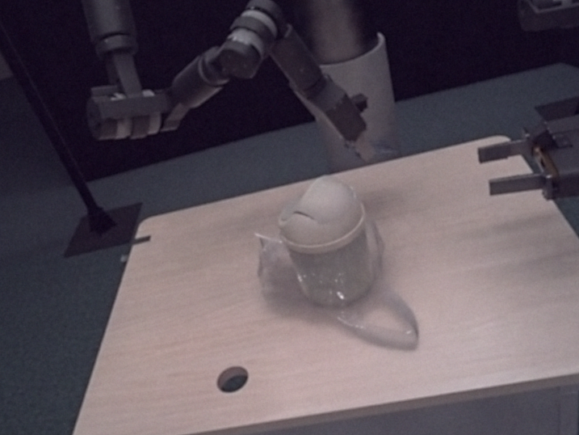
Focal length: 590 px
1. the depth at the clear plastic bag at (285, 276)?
90.3 cm
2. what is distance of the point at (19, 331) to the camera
216.9 cm
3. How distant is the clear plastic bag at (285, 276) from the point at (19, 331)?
166.5 cm
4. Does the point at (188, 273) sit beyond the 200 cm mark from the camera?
No
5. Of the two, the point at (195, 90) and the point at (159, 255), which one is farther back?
The point at (159, 255)
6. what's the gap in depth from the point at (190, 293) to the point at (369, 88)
20.0 cm
